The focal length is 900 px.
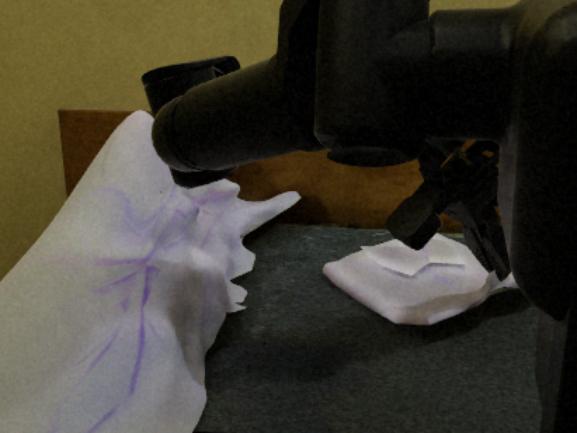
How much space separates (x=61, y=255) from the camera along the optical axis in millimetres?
1126

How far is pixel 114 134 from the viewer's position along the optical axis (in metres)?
1.253

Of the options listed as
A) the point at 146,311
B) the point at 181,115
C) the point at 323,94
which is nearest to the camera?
the point at 323,94

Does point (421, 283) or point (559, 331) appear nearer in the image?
point (559, 331)

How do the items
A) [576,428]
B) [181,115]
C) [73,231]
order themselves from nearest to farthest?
1. [576,428]
2. [181,115]
3. [73,231]

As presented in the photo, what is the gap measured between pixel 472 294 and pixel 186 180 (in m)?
0.451

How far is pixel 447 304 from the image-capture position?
3.858 ft

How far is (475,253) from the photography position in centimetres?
119.1

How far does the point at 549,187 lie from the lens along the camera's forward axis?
579 millimetres

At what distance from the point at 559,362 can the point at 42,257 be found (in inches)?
28.17

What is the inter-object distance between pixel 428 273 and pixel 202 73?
51.9 centimetres

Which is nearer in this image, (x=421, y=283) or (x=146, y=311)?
(x=146, y=311)

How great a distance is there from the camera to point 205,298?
3.822ft

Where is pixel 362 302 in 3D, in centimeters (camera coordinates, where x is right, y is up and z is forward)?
(10.2, -11.9, 124.3)

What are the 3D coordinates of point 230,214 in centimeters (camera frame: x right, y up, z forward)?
(-8.8, 0.3, 137.3)

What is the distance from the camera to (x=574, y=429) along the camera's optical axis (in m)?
0.628

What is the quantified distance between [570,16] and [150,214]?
740mm

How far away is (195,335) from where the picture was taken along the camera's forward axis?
1112 mm

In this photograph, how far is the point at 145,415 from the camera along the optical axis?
0.990 meters

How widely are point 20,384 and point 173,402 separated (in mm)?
177

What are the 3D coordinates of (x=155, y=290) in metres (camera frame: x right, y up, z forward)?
(-0.163, -0.090, 1.094)

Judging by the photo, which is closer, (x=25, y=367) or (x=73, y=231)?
(x=25, y=367)

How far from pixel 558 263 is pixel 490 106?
0.134 meters
